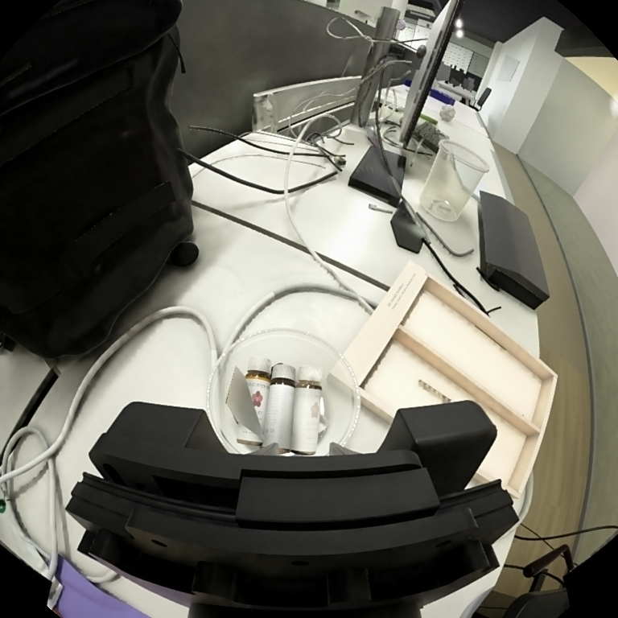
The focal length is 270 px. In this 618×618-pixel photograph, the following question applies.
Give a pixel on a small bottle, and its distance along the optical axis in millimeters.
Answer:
(307, 409), 216 millimeters

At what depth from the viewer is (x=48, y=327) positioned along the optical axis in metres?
0.202

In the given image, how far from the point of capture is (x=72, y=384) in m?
0.228

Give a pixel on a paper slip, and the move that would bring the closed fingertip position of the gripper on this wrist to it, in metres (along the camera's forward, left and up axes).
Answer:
(241, 407), offset (0.060, 0.052, 0.002)

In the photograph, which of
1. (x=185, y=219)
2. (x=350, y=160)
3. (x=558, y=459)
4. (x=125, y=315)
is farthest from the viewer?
(x=558, y=459)

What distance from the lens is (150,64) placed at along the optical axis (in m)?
0.170

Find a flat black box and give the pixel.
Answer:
[385,188]

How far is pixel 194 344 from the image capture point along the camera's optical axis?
0.284 metres

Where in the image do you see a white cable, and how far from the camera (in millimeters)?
(162, 313), 289 millimeters

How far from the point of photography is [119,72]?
0.147 m

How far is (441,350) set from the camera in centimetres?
30.3

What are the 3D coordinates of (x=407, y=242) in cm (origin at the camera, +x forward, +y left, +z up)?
(41.7, -16.1, 10.8)

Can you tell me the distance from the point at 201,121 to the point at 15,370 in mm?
573

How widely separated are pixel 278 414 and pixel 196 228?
310 millimetres

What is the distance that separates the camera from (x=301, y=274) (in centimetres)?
35.7

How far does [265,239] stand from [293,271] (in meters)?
0.072

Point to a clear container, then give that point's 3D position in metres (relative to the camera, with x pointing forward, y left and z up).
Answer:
[447,202], at (0.447, -0.264, 0.203)

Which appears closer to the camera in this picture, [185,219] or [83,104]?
[83,104]

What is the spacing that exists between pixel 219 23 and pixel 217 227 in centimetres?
44.3

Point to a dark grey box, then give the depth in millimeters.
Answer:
[500, 217], 459 millimeters

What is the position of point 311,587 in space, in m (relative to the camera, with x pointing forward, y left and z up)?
(0.027, 0.000, -0.044)

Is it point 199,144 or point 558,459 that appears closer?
point 199,144

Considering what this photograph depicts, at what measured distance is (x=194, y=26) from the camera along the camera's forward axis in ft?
0.877
